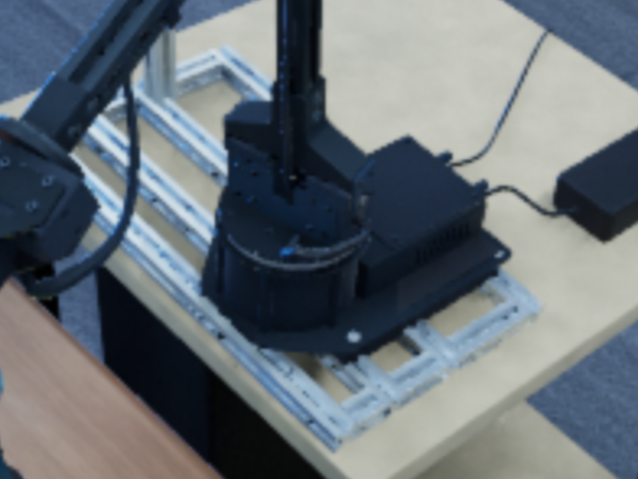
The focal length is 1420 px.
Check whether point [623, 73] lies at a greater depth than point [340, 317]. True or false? true
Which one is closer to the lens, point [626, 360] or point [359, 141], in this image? point [359, 141]
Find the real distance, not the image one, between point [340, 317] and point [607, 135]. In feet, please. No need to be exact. 1ft
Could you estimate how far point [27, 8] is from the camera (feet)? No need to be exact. 8ft
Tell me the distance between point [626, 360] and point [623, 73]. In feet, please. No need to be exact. 2ft
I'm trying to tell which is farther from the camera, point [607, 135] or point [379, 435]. point [607, 135]
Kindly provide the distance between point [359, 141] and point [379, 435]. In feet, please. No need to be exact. 1ft
